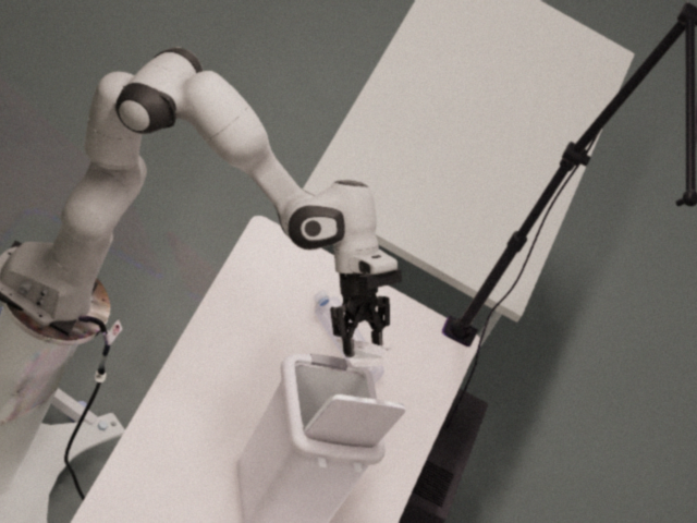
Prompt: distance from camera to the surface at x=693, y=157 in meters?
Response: About 4.29 meters from the camera.

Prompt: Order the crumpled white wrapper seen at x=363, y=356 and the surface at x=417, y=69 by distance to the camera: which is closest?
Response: Pretty sure it's the crumpled white wrapper seen at x=363, y=356.

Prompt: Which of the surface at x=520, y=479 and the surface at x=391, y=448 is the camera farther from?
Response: It would be the surface at x=520, y=479.

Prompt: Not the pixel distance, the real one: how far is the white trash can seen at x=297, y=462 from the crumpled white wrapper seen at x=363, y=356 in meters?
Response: 0.24 meters or so.

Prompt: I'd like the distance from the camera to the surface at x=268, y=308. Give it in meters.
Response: It's 5.09 meters away.

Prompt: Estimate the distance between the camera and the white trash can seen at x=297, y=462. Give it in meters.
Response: 4.44 meters from the camera.

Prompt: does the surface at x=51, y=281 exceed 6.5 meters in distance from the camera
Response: no

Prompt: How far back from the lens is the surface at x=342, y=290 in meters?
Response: Its depth is about 4.46 meters.

